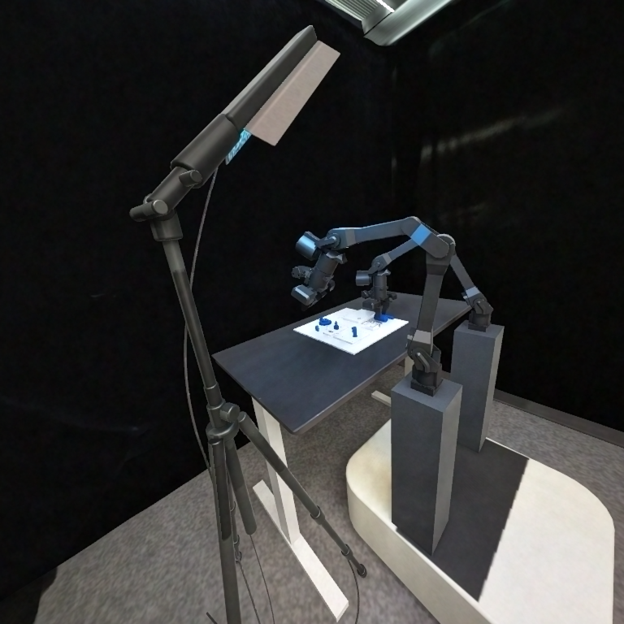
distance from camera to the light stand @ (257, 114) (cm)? 41.1
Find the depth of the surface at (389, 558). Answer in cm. 92.3
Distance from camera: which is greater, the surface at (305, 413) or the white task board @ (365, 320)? white task board @ (365, 320)
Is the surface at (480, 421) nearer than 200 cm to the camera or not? Yes
